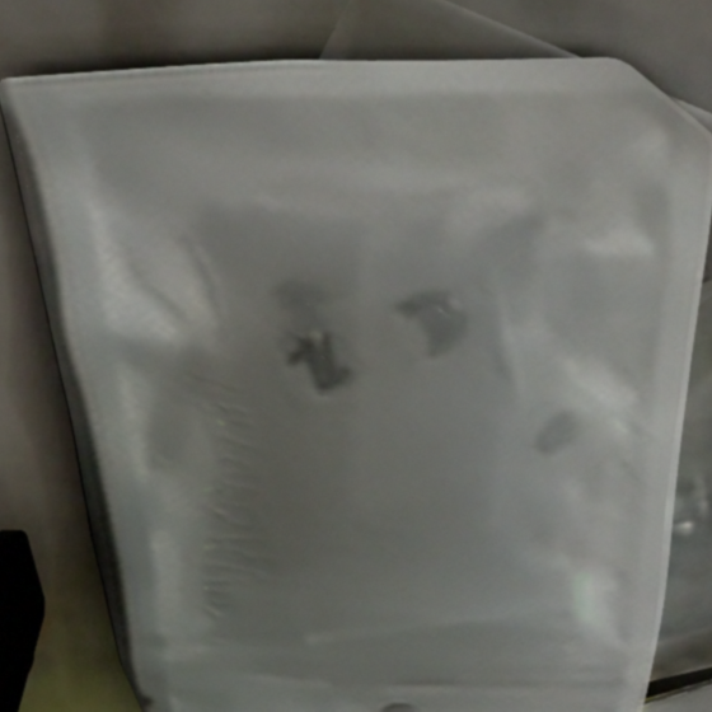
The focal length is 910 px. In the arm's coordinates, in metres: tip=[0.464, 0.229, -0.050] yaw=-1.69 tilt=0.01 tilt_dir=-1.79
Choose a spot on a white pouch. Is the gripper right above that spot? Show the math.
White pouch: at (424, 379)
Going straight down, the gripper lands at: (383, 541)
Offset right in the image ≈ 0.005 m
Offset up in the image ≈ 0.024 m
Image right, in the arm's axes = (cos(yaw), sin(yaw)) = (cos(-1.69), sin(-1.69)) = (-0.119, -0.993)
Image up, in the arm's axes = (-sin(yaw), cos(yaw)) = (0.993, -0.119)
Move = offset right × image right + offset up × image up = 0.005 × (-0.119, -0.993) + 0.024 × (0.993, -0.119) = (0.023, -0.008) m
New position = tip + move = (0.464, 0.229) + (0.023, -0.008) = (0.487, 0.221) m
Length of the move = √(0.023² + (-0.008)²) = 0.024 m
Lined up (within 0.02 m)? 0.024 ≥ 0.02, so no
